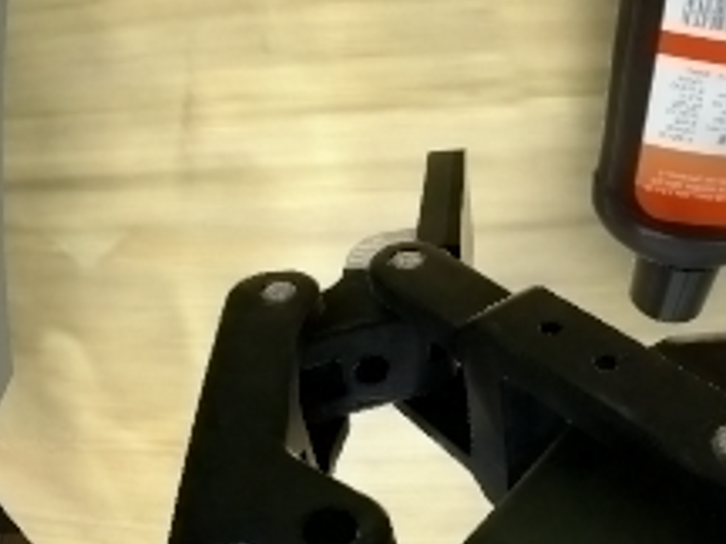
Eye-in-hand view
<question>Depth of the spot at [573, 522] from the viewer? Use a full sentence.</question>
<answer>In this image, the depth of the spot at [573, 522] is roughly 7.5 centimeters.</answer>
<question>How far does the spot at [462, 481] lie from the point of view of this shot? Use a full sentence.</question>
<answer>Relative to the camera, the spot at [462, 481] sits at a depth of 38.7 centimeters.</answer>
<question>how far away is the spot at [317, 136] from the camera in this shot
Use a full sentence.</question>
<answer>From where the picture was taken, the spot at [317, 136] is about 27.0 centimeters away.</answer>
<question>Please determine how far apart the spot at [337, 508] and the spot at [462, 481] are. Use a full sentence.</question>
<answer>The straight-line distance between the spot at [337, 508] and the spot at [462, 481] is 32.1 centimeters.</answer>
